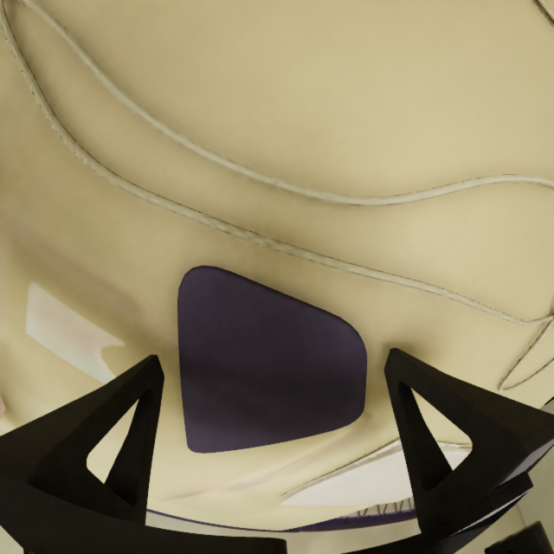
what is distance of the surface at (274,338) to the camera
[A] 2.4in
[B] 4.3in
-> B
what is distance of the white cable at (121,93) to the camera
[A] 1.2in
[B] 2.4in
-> B
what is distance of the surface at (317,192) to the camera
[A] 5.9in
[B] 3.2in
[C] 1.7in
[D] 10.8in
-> B
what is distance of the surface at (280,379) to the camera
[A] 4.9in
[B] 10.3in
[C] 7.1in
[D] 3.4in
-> A
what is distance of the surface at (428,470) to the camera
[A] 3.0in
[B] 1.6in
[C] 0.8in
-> A
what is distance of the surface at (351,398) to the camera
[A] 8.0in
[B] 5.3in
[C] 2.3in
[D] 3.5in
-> B
